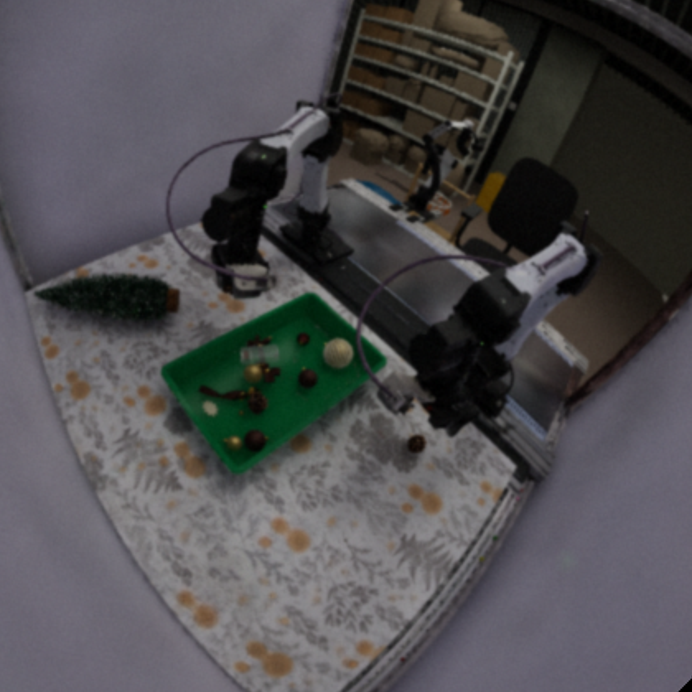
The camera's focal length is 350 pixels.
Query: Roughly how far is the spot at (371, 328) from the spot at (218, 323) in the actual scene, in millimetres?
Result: 380
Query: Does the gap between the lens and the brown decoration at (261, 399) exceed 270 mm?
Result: yep
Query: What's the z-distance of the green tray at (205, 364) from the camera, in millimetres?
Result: 654
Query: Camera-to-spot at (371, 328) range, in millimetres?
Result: 888
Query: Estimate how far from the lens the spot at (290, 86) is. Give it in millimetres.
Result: 863
